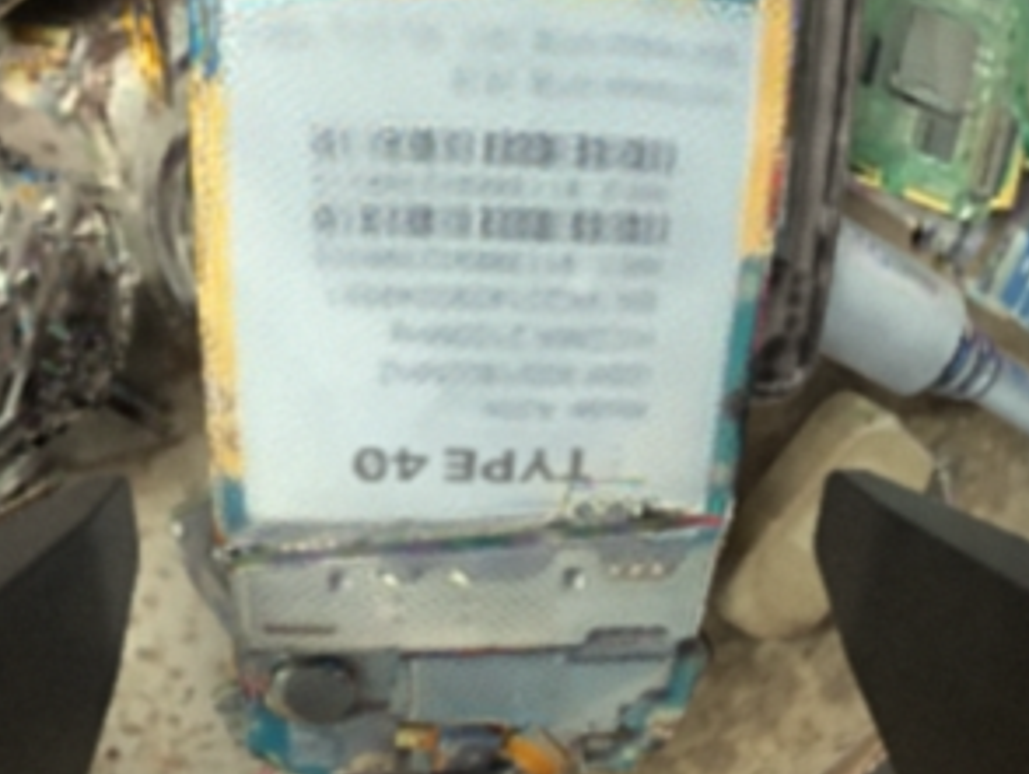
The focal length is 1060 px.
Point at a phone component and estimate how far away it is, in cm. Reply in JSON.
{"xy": [414, 187], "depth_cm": 10.2}
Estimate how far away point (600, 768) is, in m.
0.136
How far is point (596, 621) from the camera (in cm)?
12.4
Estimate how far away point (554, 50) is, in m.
0.097
